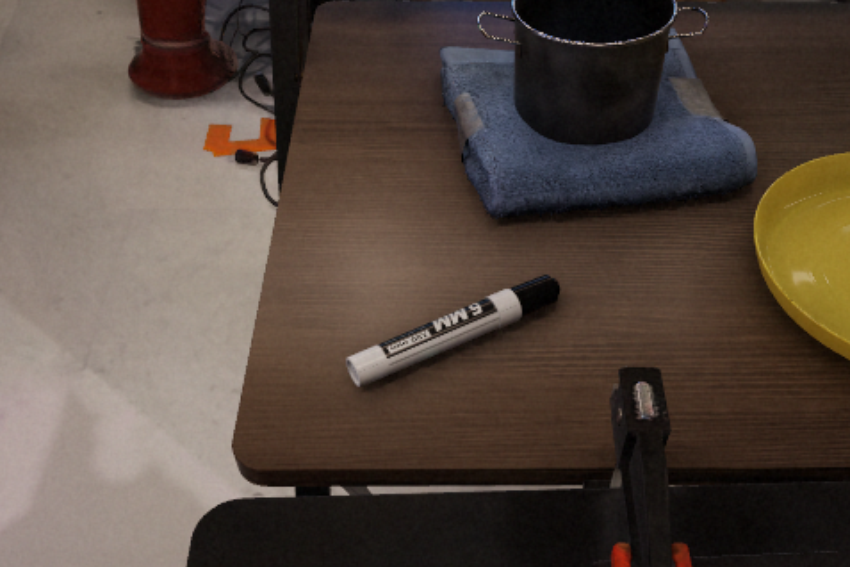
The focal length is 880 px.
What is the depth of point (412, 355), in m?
0.441
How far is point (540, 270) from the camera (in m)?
0.498
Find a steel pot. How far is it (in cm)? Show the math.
Position in the image: (583, 32)
Opposite edges: (511, 7), (657, 93)
Size in pixels = √((657 − 511)² + (93 − 7)²) = 169 px
Physical size ≈ 9.9 cm
Distance from the camera = focal length × physical size / size in pixels = 880 × 9.9 / 169 = 51.6 cm
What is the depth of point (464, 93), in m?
0.564
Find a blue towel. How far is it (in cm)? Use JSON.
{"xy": [523, 157], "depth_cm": 52.1}
